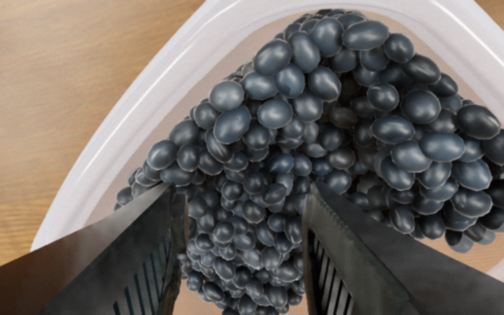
point (60,94) offset above or below gripper aim (wrist camera) (metres; use signs: + is up) = 0.002
forward gap from the jaw tips along the gripper's pointing direction to point (60,94) (metres) = 0.081
fingertips to point (83,119) (metres) = 0.112
